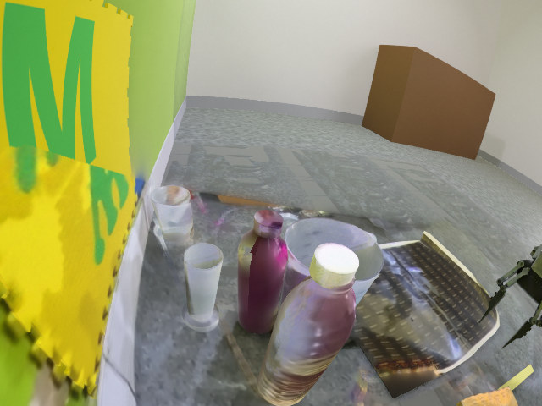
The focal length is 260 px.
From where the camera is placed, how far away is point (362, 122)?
194.7 centimetres

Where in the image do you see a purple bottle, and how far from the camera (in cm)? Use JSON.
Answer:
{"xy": [257, 267], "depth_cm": 25.9}

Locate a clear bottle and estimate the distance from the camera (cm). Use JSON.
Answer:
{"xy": [318, 314], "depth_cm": 15.9}

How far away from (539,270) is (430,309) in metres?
0.23

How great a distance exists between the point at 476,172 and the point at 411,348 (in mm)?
1800

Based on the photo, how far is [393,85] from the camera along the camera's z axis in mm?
1559

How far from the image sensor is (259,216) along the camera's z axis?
258mm

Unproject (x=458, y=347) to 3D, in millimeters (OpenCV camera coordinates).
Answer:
(319, 246, 317)

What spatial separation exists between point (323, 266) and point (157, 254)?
0.37 m

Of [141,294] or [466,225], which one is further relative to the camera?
[466,225]

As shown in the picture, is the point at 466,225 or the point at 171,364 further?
the point at 466,225

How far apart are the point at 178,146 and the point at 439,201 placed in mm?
1013

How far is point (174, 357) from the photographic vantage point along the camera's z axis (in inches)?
10.92

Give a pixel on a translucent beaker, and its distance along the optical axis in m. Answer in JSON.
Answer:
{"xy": [165, 203], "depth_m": 0.485}

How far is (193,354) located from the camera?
0.942 feet

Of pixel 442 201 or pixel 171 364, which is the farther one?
pixel 442 201

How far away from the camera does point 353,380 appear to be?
28.0cm

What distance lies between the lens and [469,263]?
0.54m

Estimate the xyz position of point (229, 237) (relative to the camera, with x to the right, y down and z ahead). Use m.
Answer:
(-0.083, 0.068, 0.514)

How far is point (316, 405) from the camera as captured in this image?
0.809 feet

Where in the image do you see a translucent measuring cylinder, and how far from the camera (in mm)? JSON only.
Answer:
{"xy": [202, 293], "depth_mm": 297}
